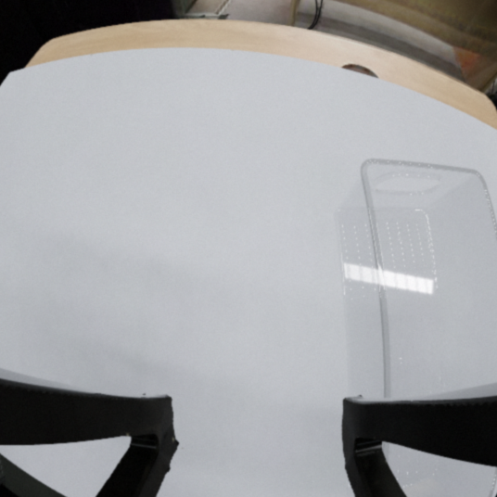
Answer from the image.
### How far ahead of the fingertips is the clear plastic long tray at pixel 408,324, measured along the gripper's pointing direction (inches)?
5.2 in

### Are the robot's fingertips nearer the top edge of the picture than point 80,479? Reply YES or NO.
YES

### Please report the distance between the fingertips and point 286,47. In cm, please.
37.5 cm

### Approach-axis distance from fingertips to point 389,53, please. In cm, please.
18.8 cm

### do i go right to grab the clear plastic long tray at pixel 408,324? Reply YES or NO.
YES

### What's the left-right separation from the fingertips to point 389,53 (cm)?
right: 17.8 cm

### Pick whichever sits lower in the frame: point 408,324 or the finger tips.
the finger tips

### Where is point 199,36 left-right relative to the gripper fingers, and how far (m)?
left: 0.088 m

